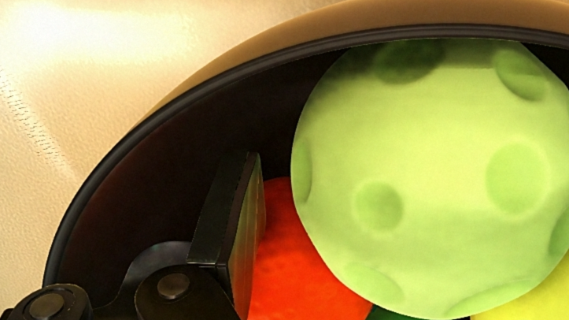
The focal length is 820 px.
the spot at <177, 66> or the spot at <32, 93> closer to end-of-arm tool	the spot at <177, 66>
